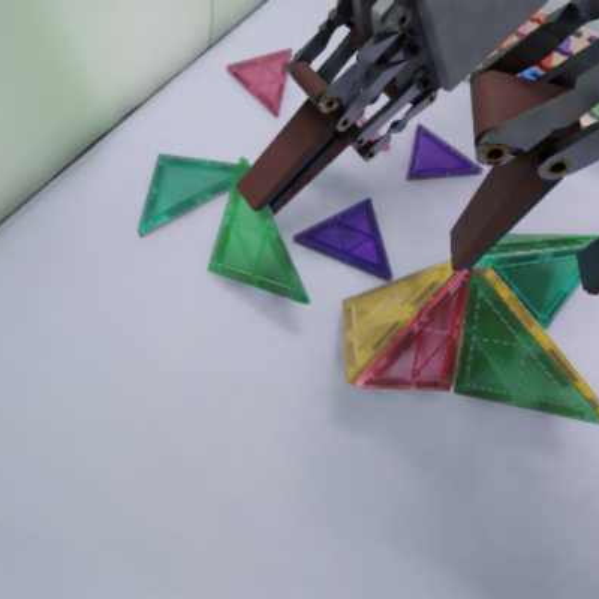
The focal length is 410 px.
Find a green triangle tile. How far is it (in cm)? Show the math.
Position in the image: (515, 355)
Endpoints: (477, 398), (540, 344)
Apparent size = sqrt((540 - 477)^2 + (398 - 344)^2) = 83 px
Real size: about 4.4 cm
Depth = focal length * real size / apparent size = 410 * 4.4 / 83 = 21.7 cm
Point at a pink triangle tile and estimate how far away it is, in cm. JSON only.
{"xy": [439, 334], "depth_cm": 22.0}
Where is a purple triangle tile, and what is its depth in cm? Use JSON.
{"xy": [433, 153], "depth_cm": 34.3}
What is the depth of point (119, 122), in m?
0.312
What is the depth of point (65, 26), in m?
0.242
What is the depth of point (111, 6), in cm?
26.6
